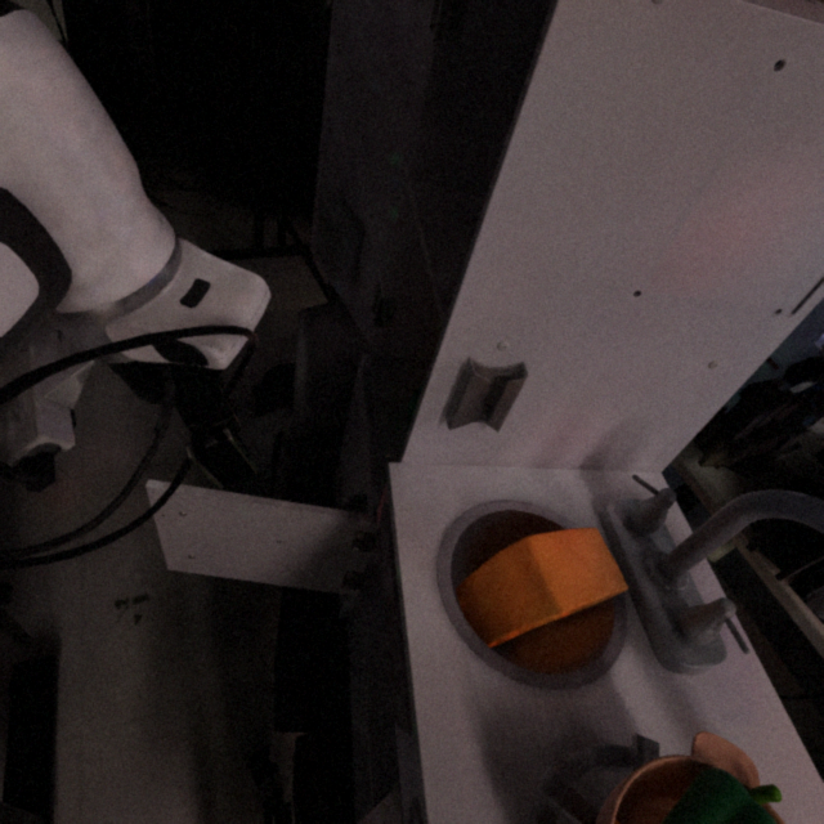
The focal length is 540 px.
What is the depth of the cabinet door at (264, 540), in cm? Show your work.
Physical size ≈ 23.8 cm
Endpoints: (155, 524), (369, 556)
Size in pixels = √((369 - 155)² + (556 - 524)²) = 216 px
Distance = focal length · physical size / size in pixels = 540 · 23.8 / 216 = 59.5 cm
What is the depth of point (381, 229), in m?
0.659
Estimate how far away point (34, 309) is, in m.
0.252
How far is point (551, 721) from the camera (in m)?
0.387
